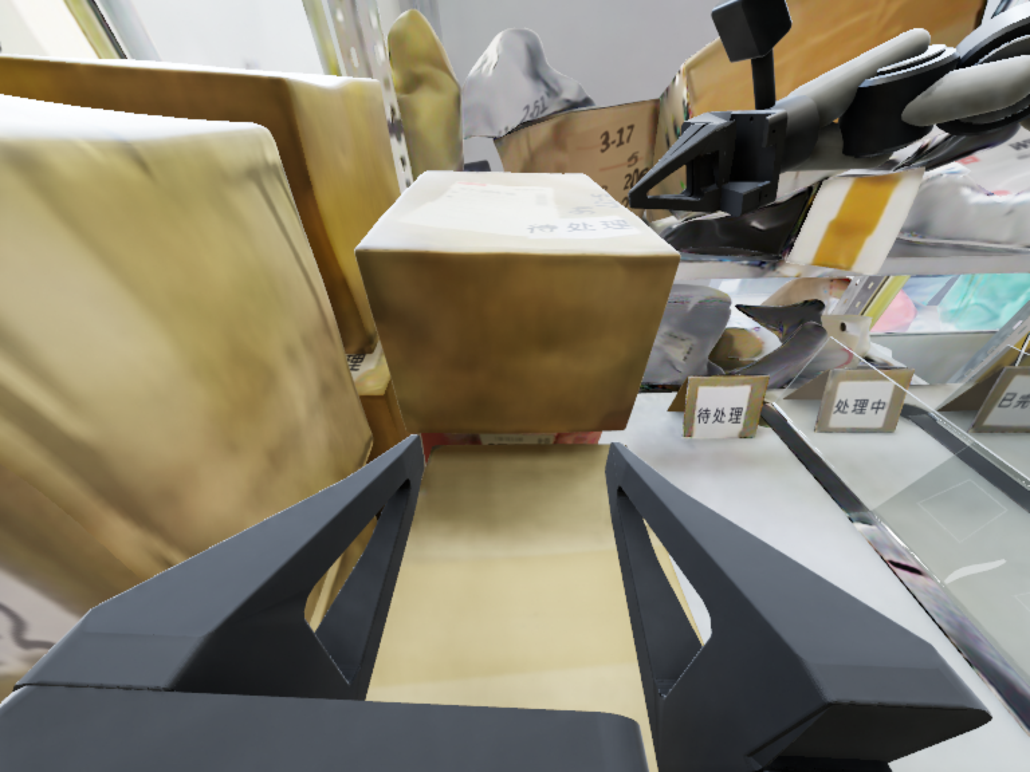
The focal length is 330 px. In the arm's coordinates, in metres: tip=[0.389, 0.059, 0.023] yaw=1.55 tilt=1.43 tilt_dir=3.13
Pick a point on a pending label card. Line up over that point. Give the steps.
Pending label card: at (710, 400)
Going straight down, the gripper lands at: (521, 554)
Gap right in the picture ≈ 0.253 m
Gap up in the picture ≈ 0.276 m
Picture right, in the arm's axes = (cos(yaw), sin(yaw)) = (cos(1.55), sin(1.55)) = (0.021, 1.000)
Picture up, in the arm's axes = (-sin(yaw), cos(yaw)) = (-1.000, 0.021)
Move = gap right × picture right + gap up × picture up = 0.253 × (0.021, 1.000) + 0.276 × (-1.000, 0.021) = (-0.271, 0.259) m
Target = tip + move = (0.389, 0.059) + (-0.271, 0.259) = (0.118, 0.318) m
Distance to move = √((-0.271)² + 0.259²) = 0.375 m
Lined up before the move (within 0.02 m)? 0.375 ≥ 0.02, so no
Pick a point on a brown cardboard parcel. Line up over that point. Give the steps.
Brown cardboard parcel: at (479, 308)
Going straight down, the gripper lands at: (521, 554)
Gap right in the picture ≈ -0.017 m
Gap up in the picture ≈ 0.064 m
Picture right, in the arm's axes = (cos(yaw), sin(yaw)) = (cos(1.55), sin(1.55)) = (0.021, 1.000)
Picture up, in the arm's axes = (-sin(yaw), cos(yaw)) = (-1.000, 0.021)
Move = gap right × picture right + gap up × picture up = -0.017 × (0.021, 1.000) + 0.064 × (-1.000, 0.021) = (-0.064, -0.016) m
Target = tip + move = (0.389, 0.059) + (-0.064, -0.016) = (0.325, 0.043) m
Distance to move = √((-0.064)² + (-0.016)²) = 0.066 m
Lined up before the move (within 0.02 m)? 0.066 ≥ 0.02, so no
